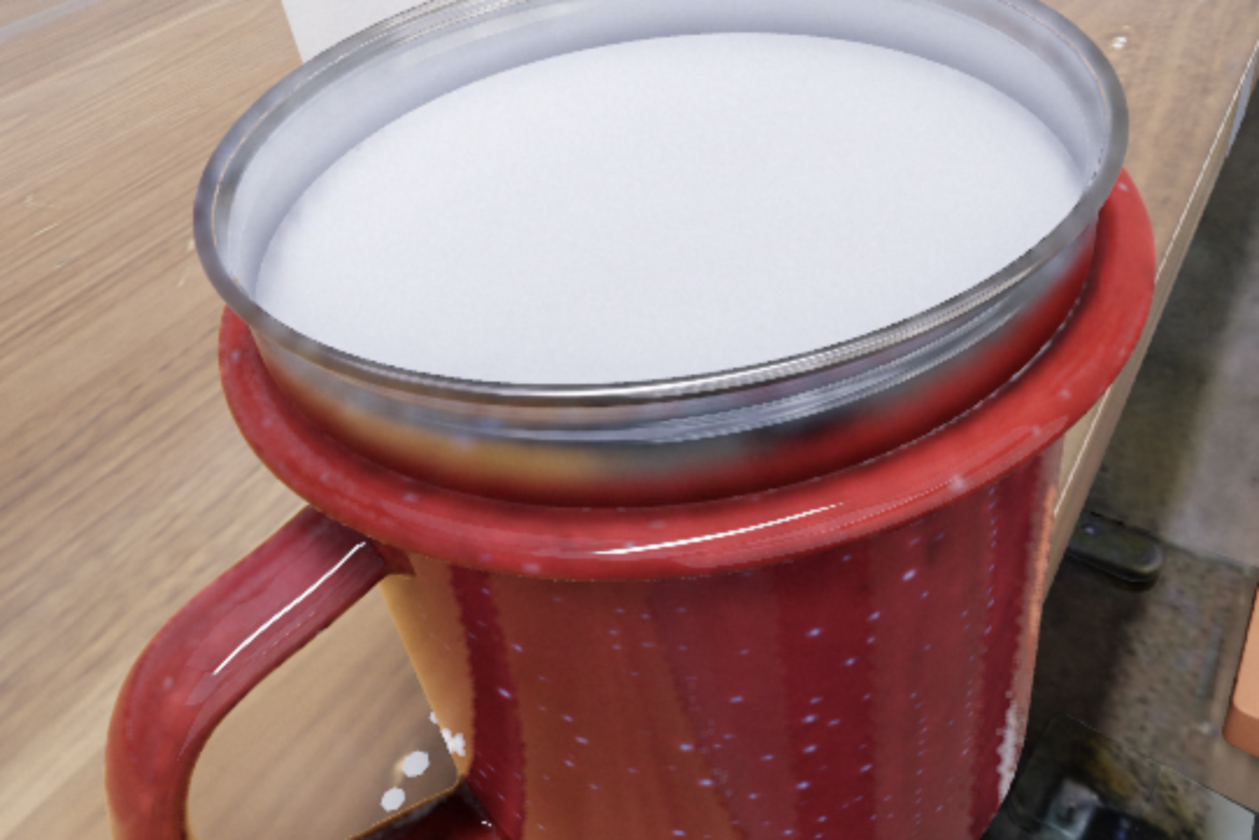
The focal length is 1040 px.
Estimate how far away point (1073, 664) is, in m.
1.096
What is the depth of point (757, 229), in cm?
10.2
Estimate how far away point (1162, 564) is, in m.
1.149
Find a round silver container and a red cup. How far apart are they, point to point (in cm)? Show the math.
Round silver container: at (629, 138), depth: about 12.0 cm
Red cup: at (866, 729), depth: about 9.7 cm
Difference in the image plane: about 6.3 cm
Depth difference = 12.0 - 9.7 = 2.3 cm
Distance = sqrt(difference in the image plane^2 + depth difference^2) = sqrt(6.3^2 + 2.3^2) = 6.7 cm
